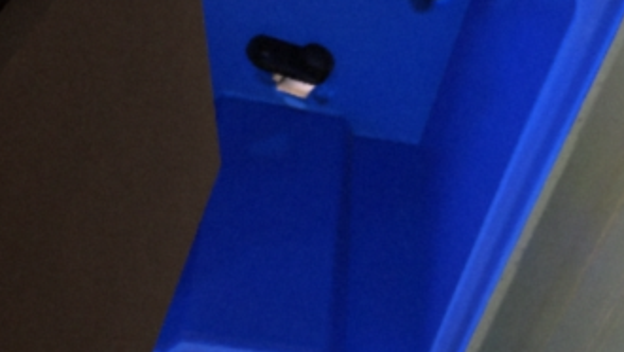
Let me know the depth of point <252, 237>.
Answer: The scene depth at point <252, 237> is 73.5 cm.
Straight-line distance, point <140, 120> to point <108, 324>?
Answer: The Euclidean distance from point <140, 120> to point <108, 324> measures 1.2 cm.
distance from camera to point <208, 144>?
Answer: From where the picture was taken, point <208, 144> is about 8.8 cm away.
Need the farther of point <509, 205> and point <108, 324> from the camera.
Answer: Ranking point <509, 205> and point <108, 324> by depth, the farther comes out as point <509, 205>.
Along the viewing direction, how far away is point <140, 120>?
Answer: The distance from the camera to point <140, 120> is 7.1 cm.
Taking depth into account, what's the distance between point <208, 144> and point <509, 205>?
Answer: Straight-line distance, point <208, 144> to point <509, 205>: 49.8 cm.
What's the distance to point <123, 156> from the camera position?
Answer: The depth of point <123, 156> is 6.8 cm.
What's the length of the vector from point <123, 156> to point <17, 65>?
Answer: A straight line from point <123, 156> to point <17, 65> would be 1.6 cm long.
